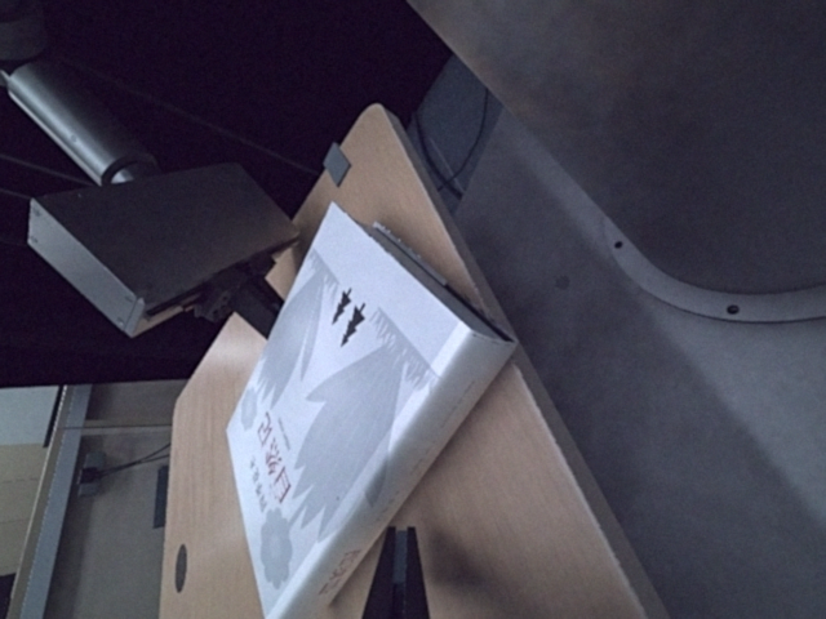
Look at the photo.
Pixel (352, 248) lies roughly 16.0 cm from the fingertips.
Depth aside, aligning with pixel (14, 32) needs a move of 24.6 cm left and 29.8 cm up.
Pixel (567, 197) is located 32.7 cm from the end effector's fingertips.
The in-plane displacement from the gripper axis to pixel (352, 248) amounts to 2.9 cm left and 15.7 cm up.
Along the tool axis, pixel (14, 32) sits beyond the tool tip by 2.1 cm.
